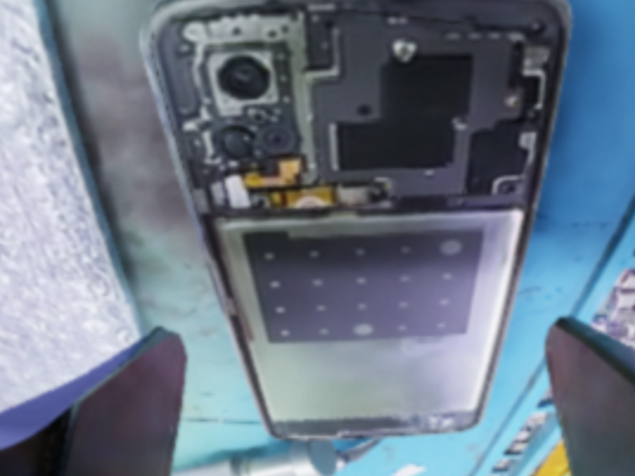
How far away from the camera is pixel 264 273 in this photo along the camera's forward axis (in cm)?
14.4

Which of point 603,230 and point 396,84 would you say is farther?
point 603,230

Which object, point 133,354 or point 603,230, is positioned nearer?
point 133,354

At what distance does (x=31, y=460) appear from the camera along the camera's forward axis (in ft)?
0.269

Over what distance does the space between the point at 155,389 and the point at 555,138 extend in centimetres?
9.8

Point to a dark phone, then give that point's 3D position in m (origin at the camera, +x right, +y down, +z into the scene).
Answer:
(380, 320), at (0.015, 0.021, 0.157)

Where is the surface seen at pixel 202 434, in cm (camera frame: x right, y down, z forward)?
(-4.3, 7.3, 22.8)

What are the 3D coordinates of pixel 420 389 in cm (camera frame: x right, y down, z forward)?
(3.0, 4.5, 18.4)

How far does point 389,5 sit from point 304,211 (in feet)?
0.161

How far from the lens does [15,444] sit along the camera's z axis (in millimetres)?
79

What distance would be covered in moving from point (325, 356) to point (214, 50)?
94 mm

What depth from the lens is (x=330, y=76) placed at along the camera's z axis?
108 millimetres

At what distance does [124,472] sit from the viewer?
0.109 metres

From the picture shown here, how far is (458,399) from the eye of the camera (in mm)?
189

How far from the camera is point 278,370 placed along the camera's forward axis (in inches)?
6.92

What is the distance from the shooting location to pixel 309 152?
120mm
